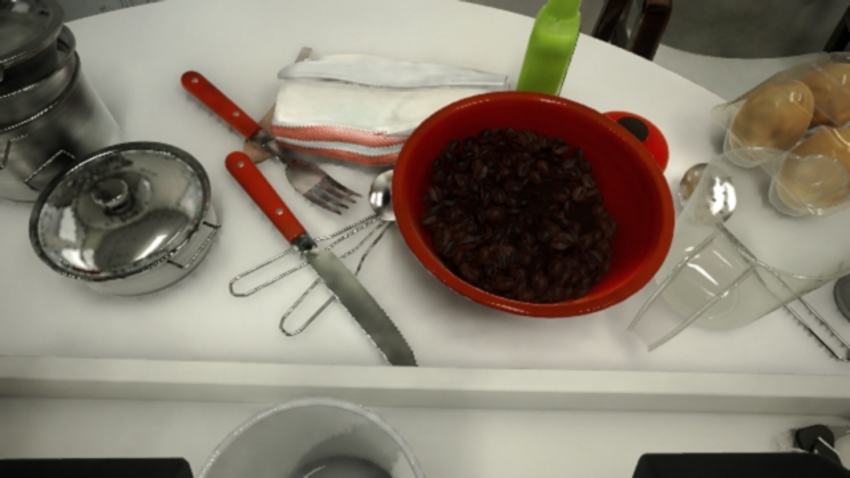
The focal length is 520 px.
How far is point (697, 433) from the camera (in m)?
0.278
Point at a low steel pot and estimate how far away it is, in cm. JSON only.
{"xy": [165, 278], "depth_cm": 30.5}
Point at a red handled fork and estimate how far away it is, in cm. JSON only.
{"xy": [195, 84], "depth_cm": 39.3}
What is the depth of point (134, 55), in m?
0.431
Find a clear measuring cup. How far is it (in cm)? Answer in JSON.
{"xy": [732, 239], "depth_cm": 33.4}
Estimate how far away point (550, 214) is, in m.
0.325
